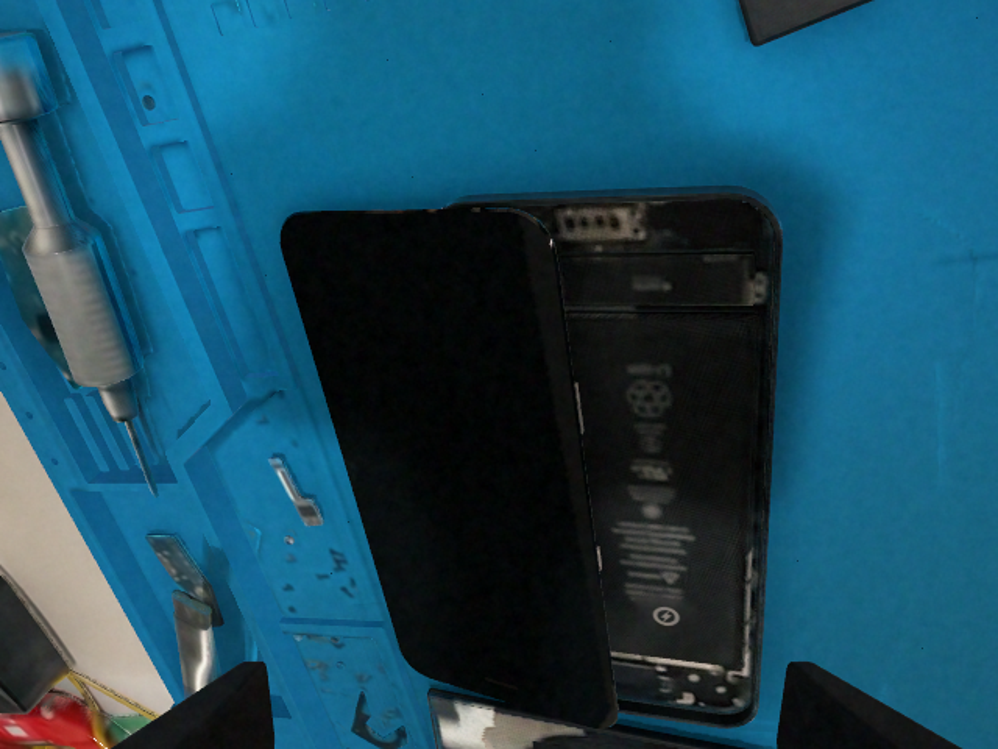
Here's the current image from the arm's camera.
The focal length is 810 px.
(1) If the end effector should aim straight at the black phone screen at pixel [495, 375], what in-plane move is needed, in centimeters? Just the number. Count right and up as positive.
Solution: (-0.4, +2.0)
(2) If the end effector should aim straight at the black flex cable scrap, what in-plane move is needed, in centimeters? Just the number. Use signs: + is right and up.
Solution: (-3.9, -12.1)
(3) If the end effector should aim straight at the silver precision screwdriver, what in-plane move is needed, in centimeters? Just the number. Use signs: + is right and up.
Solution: (-9.5, +3.2)
